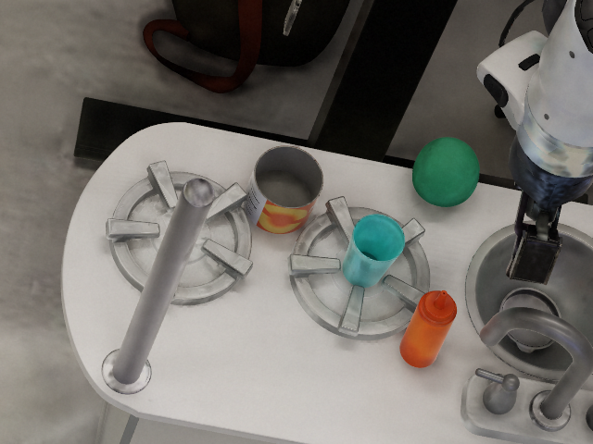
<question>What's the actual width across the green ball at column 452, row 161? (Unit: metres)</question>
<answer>0.06</answer>
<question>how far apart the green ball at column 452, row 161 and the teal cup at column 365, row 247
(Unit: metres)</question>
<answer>0.12</answer>
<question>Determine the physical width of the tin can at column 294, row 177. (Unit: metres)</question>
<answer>0.06</answer>
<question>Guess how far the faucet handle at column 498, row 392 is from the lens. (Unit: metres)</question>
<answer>2.06</answer>
